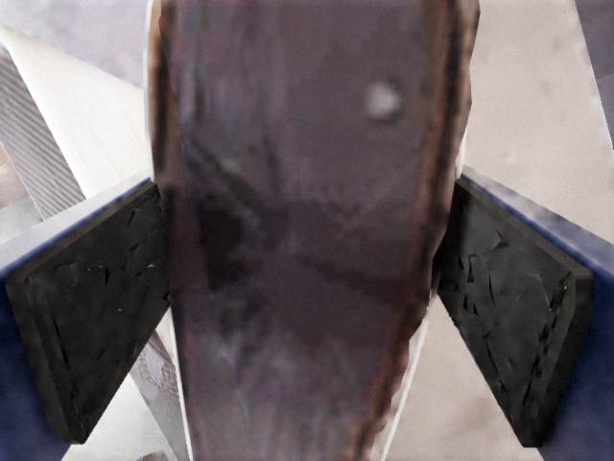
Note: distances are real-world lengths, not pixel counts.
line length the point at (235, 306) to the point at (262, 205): 2 cm
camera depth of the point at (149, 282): 7 cm
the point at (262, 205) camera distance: 7 cm
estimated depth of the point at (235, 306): 8 cm
